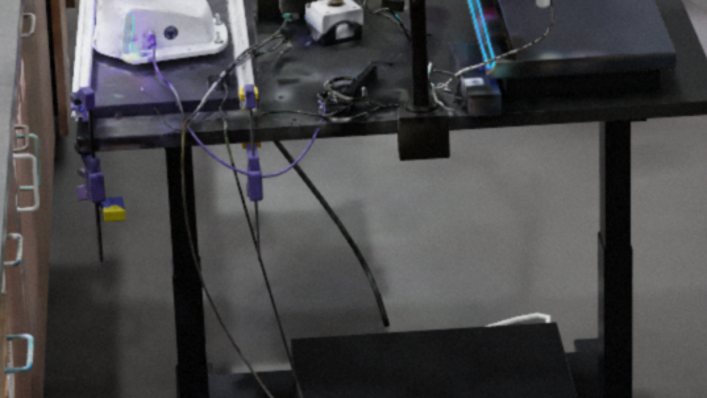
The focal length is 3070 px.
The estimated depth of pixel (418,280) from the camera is 622 cm.
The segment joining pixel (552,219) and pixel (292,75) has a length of 155 cm.
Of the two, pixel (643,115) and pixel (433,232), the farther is pixel (433,232).
